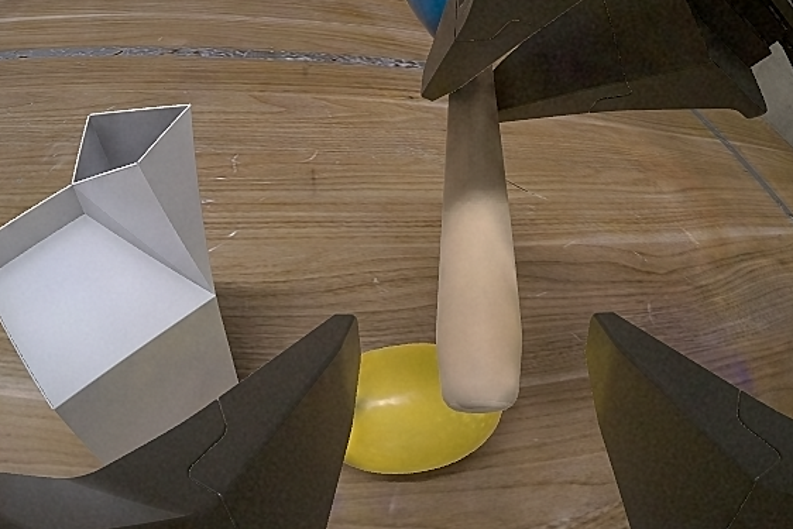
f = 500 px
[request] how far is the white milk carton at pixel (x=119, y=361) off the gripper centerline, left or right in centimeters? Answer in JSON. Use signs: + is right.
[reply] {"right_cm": -11.6}
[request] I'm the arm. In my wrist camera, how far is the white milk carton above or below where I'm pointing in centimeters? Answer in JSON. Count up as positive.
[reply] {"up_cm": -4.2}
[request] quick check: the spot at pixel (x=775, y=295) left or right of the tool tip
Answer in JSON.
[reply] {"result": "right"}
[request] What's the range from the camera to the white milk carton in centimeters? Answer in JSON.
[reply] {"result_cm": 13.6}
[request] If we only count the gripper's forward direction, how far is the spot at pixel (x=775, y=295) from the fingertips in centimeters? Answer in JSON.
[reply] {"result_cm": 25.4}
